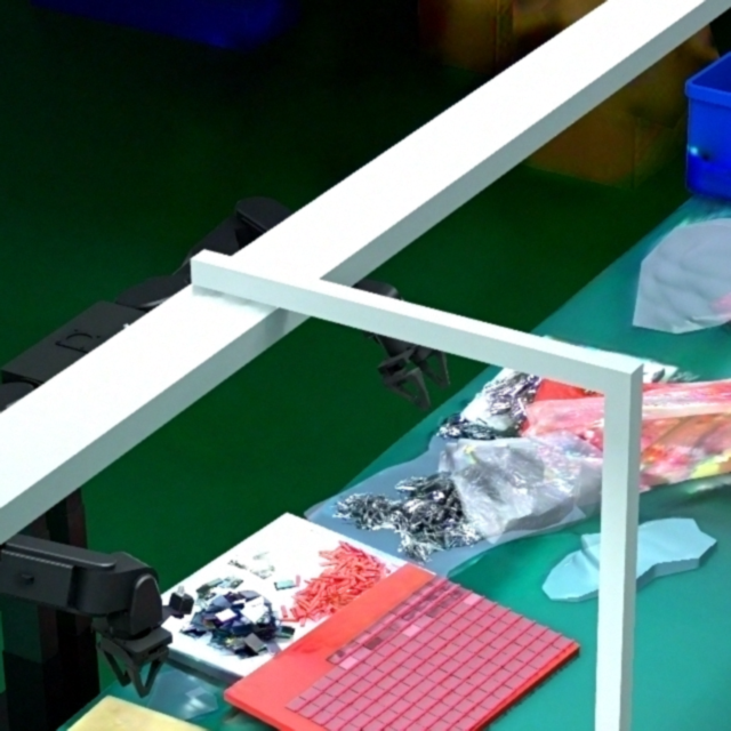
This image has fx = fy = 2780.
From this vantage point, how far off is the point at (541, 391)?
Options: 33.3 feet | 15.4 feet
15.4 feet
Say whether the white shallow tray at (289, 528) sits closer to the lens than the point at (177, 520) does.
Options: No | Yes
Yes
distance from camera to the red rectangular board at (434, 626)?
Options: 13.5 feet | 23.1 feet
13.5 feet
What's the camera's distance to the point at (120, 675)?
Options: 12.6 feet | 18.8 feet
12.6 feet
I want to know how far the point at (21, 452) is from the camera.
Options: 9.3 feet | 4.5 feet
9.3 feet
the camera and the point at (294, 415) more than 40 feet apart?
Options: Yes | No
No
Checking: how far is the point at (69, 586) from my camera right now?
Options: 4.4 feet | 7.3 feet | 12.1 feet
12.1 feet
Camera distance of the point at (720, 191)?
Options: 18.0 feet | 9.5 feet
18.0 feet
